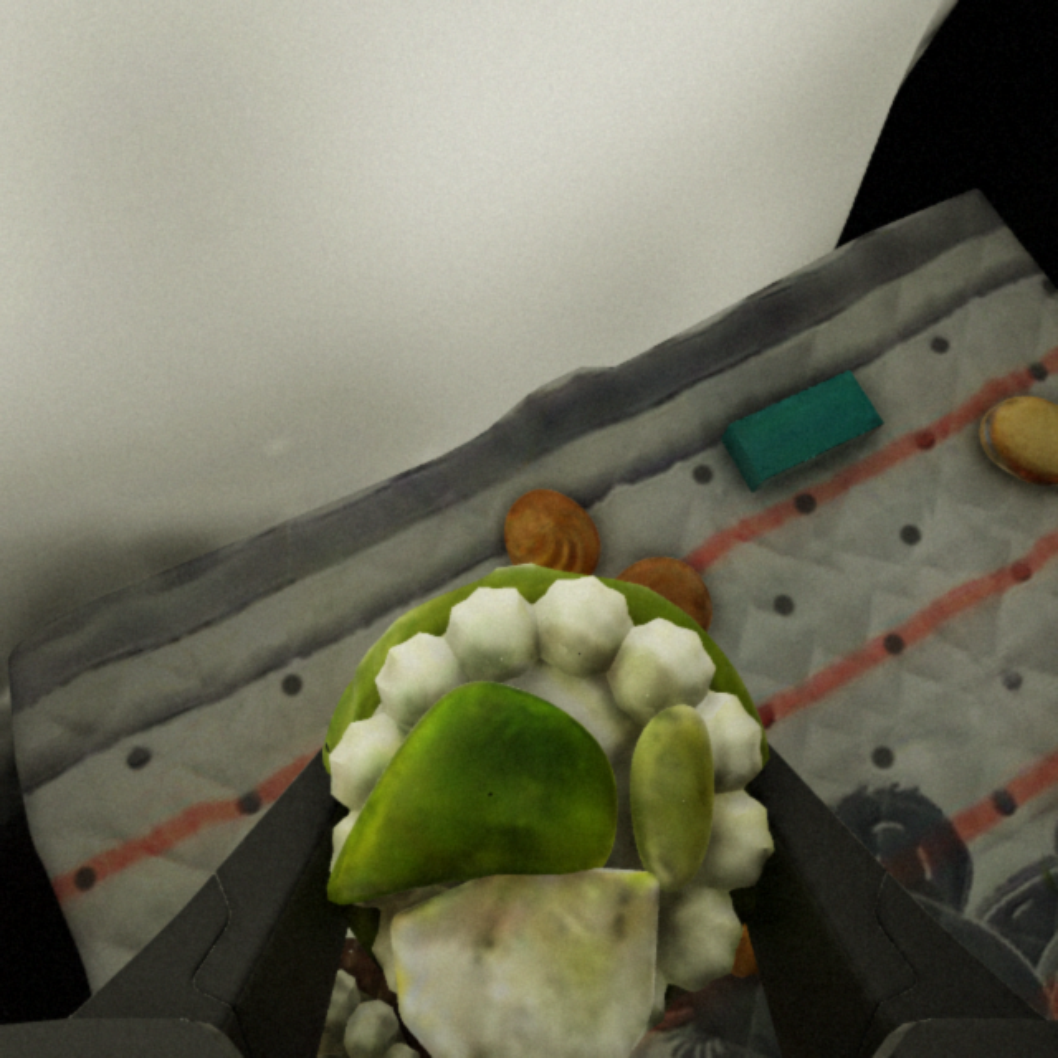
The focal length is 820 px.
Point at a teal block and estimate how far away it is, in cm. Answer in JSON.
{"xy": [764, 440], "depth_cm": 34.4}
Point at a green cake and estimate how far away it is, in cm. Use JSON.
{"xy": [602, 848], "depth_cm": 9.7}
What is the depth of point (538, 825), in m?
0.10
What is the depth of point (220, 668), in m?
0.33
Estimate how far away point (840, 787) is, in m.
0.32
